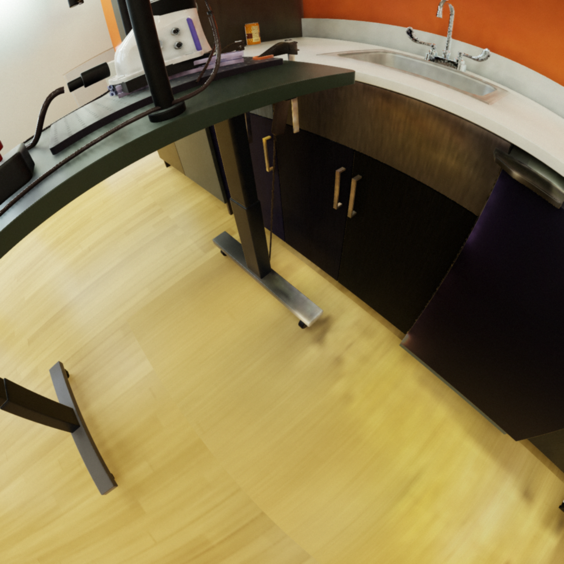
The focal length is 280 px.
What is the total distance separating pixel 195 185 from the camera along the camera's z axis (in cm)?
171.3

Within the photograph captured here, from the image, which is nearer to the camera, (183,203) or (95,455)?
(95,455)

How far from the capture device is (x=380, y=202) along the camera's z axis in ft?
2.17

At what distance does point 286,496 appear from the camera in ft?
2.36

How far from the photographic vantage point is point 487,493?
0.60 metres

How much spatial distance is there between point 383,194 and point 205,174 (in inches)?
40.36

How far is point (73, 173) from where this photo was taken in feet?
0.71

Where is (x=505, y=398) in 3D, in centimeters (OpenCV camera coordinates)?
(65.7, 34.5, 58.5)

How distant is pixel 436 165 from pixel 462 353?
517 mm

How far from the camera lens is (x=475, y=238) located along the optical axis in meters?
0.45

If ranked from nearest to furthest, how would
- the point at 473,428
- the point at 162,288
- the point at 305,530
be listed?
the point at 305,530
the point at 473,428
the point at 162,288

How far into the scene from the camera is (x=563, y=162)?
0.25 meters

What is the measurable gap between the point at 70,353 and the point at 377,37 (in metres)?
1.97

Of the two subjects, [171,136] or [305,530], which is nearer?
[171,136]

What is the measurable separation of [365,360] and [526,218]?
2.504 ft

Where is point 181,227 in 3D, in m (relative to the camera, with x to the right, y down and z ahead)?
(-0.561, -0.305, 1.475)

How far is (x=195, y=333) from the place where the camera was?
109.3cm

